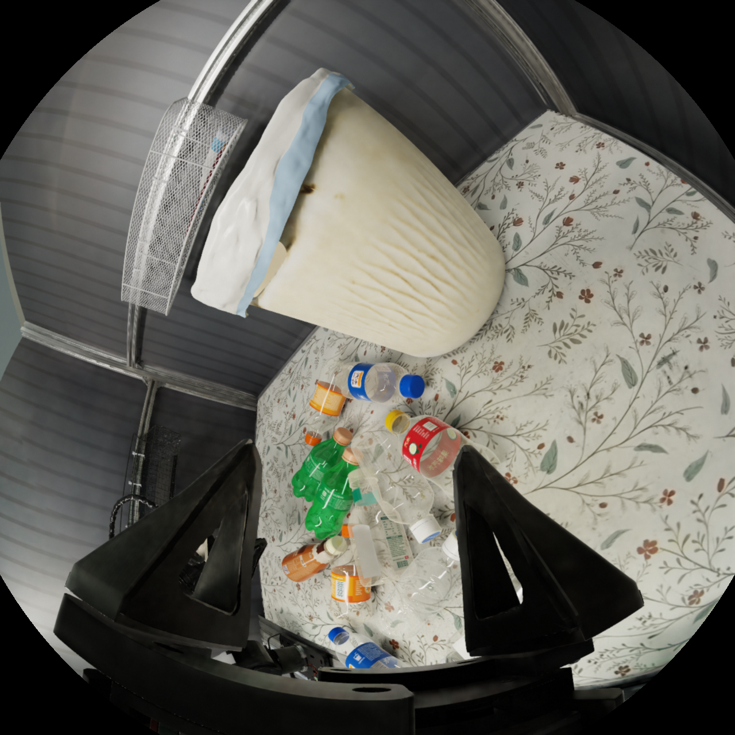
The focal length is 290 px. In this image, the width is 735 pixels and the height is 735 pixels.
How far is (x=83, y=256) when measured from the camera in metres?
0.407

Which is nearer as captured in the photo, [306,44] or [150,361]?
[306,44]

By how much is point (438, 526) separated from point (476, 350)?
0.209m

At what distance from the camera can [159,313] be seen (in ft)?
2.024

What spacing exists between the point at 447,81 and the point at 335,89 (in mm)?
350

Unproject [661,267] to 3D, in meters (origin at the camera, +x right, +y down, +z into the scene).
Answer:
(0.286, -0.097, 0.166)

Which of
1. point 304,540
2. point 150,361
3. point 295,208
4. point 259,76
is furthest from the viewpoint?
point 150,361

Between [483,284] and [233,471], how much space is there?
302 mm

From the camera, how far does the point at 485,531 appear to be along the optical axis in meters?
0.084

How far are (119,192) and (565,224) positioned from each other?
0.732 metres

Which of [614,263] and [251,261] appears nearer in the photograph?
[251,261]

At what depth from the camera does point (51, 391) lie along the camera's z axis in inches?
19.53

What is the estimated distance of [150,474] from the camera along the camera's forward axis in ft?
2.103

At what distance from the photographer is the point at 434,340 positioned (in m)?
0.332

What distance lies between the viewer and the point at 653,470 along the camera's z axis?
0.147 meters

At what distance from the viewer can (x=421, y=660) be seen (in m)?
0.236

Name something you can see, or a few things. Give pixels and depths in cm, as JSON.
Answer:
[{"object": "container", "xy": [272, 196], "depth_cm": 15.5}, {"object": "white mesh basket", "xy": [207, 187], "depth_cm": 29.8}, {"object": "clear plastic bottle", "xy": [327, 393], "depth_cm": 48.3}, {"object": "cream bin", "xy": [406, 262], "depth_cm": 23.6}]

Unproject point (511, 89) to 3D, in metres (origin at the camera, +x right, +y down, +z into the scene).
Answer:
(0.248, -0.478, 0.291)
